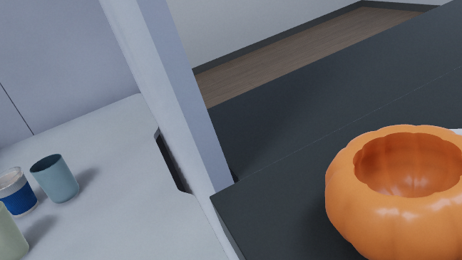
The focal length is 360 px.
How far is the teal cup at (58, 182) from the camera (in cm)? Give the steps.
Physical size ≈ 11.9 cm
Endpoints: (42, 158), (69, 199)
Size in pixels = √((69 - 42)² + (199 - 158)²) = 49 px
Depth = focal length × physical size / size in pixels = 360 × 11.9 / 49 = 87.4 cm
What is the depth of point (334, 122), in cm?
31.1
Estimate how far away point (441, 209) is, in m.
0.15
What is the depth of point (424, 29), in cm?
44.3
